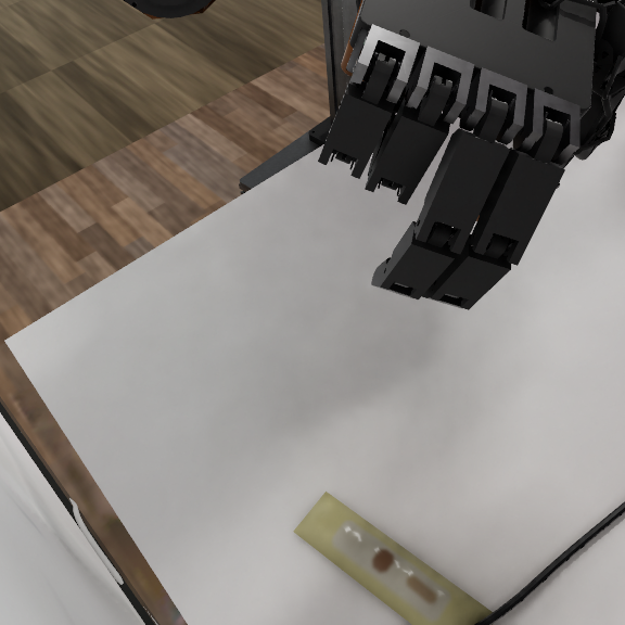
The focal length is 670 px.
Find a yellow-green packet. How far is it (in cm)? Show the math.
Pixel: (390, 568)
Opposite edges: (375, 595), (407, 550)
Apparent size = √((407 - 375)² + (595 - 550)²) = 55 px
Real size ≈ 4.1 cm
Depth = focal length × real size / apparent size = 670 × 4.1 / 55 = 49.9 cm
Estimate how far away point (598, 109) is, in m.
0.403
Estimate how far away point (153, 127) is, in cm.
219.2
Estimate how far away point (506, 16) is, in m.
0.350
